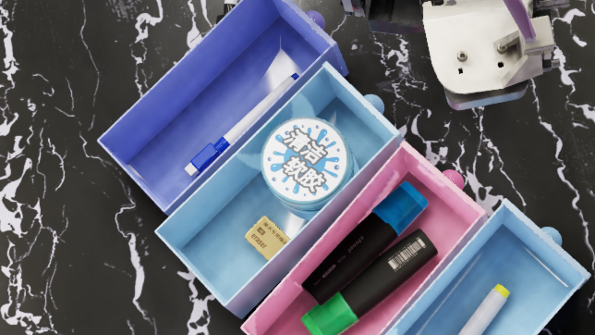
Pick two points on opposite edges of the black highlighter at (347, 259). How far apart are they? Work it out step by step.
True span ~ 7.4 cm
Opposite edges: (310, 297), (385, 223)
Span in pixels = sqrt((385 - 310)**2 + (297 - 223)**2) = 105 px
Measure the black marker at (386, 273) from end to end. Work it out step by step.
True span ~ 7.3 cm
Opposite edges: (349, 305), (428, 238)
Span in pixels = sqrt((428 - 349)**2 + (305 - 238)**2) = 104 px
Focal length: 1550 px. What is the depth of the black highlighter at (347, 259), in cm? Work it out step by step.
Distance from the camera = focal length * true span / span in pixels = 1550 * 7.4 / 105 = 109.2 cm
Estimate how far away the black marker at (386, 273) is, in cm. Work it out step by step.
Distance from the camera = focal length * true span / span in pixels = 1550 * 7.3 / 104 = 108.8 cm
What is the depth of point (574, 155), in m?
1.129
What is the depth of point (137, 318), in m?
1.130
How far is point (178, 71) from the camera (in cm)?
112.1
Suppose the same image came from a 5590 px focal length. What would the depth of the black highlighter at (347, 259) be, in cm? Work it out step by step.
Distance from the camera = focal length * true span / span in pixels = 5590 * 7.4 / 105 = 394.0 cm
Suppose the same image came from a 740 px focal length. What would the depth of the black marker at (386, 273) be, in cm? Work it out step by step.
Distance from the camera = focal length * true span / span in pixels = 740 * 7.3 / 104 = 51.9 cm
